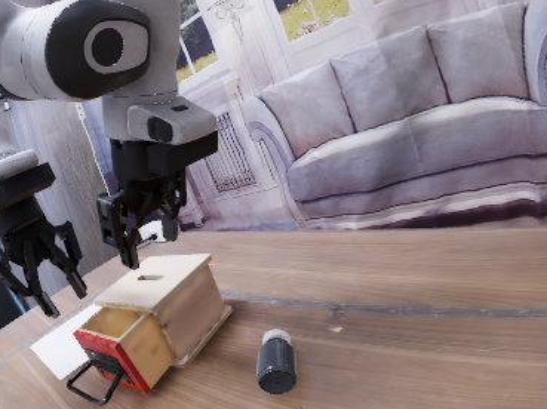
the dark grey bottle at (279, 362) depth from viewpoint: 37.4 cm
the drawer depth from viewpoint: 38.9 cm
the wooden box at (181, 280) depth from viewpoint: 48.5 cm
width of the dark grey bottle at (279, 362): 4.5 cm
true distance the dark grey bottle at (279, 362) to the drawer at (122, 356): 20.0 cm
